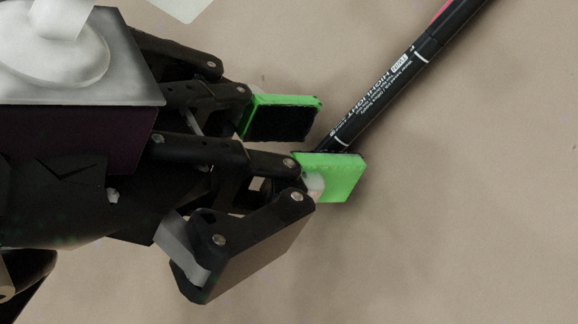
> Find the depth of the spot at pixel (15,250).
Around 12.5 inches.
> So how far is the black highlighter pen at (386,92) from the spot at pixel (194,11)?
My estimate is 6.0 inches.
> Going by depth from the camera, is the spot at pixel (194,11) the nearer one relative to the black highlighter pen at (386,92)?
Yes.
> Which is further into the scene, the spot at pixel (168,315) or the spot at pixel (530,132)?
Farther: the spot at pixel (168,315)
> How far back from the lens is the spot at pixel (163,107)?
It's 12.3 inches away.
